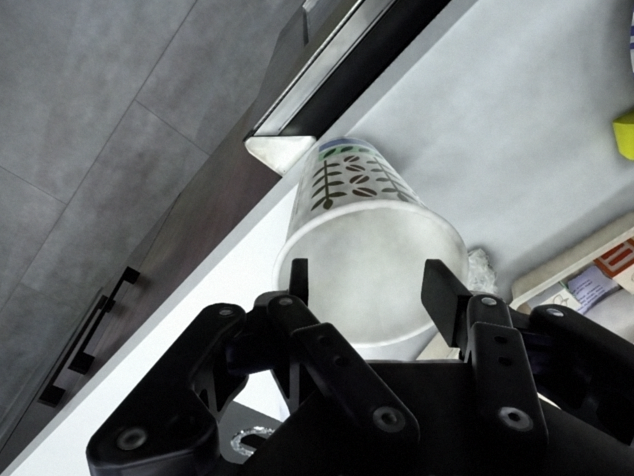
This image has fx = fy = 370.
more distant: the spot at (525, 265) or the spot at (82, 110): the spot at (82, 110)
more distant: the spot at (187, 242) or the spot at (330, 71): the spot at (187, 242)
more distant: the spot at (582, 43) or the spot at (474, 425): the spot at (582, 43)
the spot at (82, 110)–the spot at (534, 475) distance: 1277 mm
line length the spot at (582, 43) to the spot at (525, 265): 170 mm
